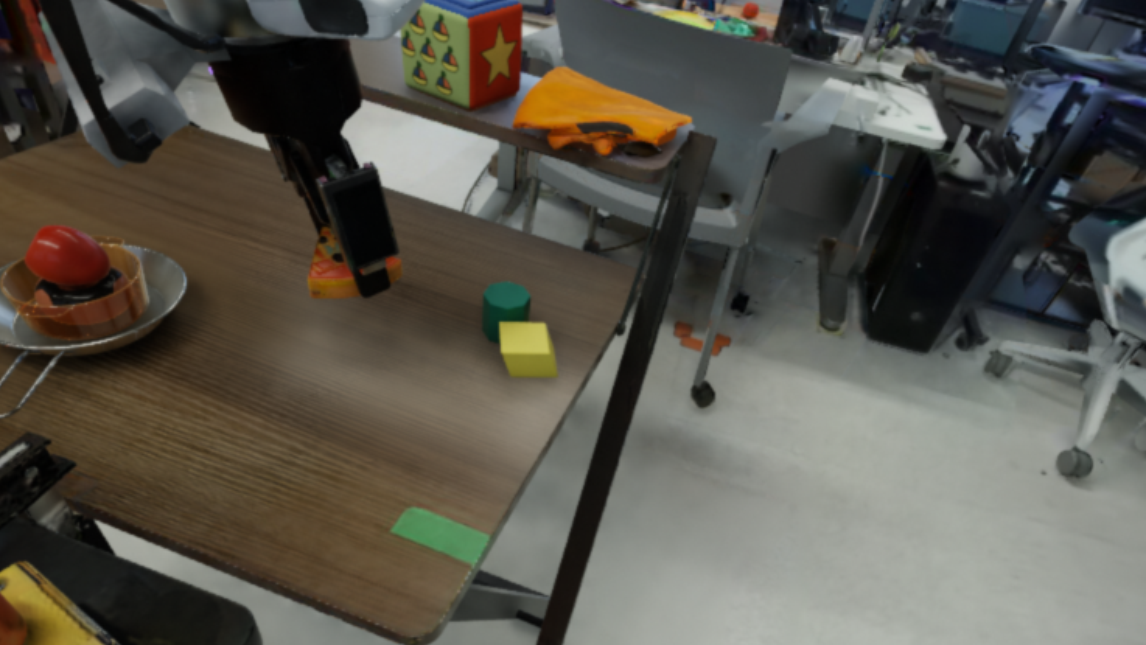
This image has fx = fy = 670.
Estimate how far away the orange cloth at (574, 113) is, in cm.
62.2
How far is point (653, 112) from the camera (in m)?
0.636
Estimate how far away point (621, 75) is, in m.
1.245
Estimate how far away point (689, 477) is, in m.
1.458
